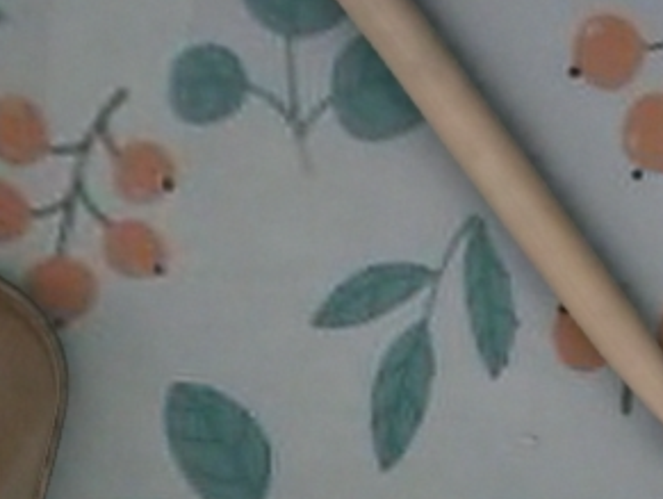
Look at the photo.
Operator: In this picture, how far from the camera is the spot at pixel x=283, y=146?
Robot: 472 mm
Operator: what depth is the spot at pixel x=381, y=465 at
Robot: 511 mm
Operator: How long would a straight line from the spot at pixel x=19, y=447 to the spot at pixel x=381, y=465 be?
Robot: 108 mm
Operator: What's the camera depth reading for the spot at pixel x=356, y=440?
Robot: 508 mm
Operator: The spot at pixel x=19, y=447 is how far from the camera?
Robot: 468 mm
